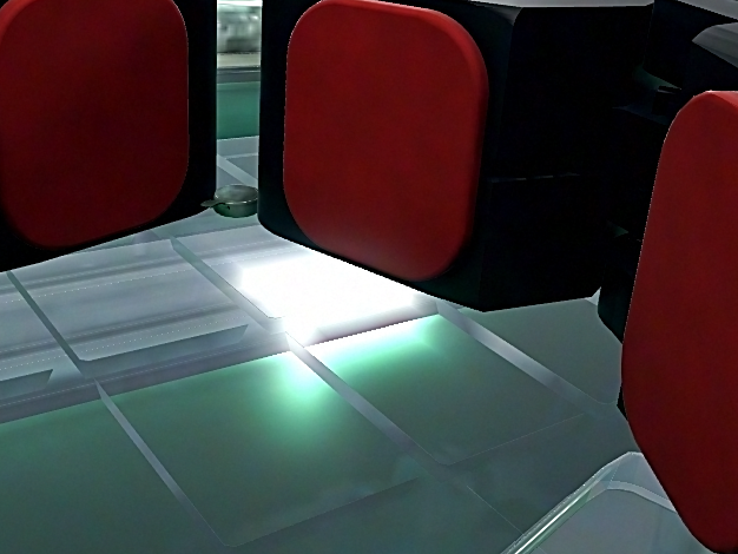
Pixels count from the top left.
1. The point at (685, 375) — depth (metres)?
That's 0.077 meters.
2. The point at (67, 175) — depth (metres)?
That's 0.114 meters.
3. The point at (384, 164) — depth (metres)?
That's 0.113 meters.
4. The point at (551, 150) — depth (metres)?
That's 0.108 meters.
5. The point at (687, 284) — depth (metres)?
That's 0.077 meters.
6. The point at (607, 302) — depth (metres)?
That's 0.117 meters.
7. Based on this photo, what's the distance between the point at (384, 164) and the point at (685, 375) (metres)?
Best guess: 0.048 meters.
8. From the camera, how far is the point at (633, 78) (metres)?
Its depth is about 0.109 meters.
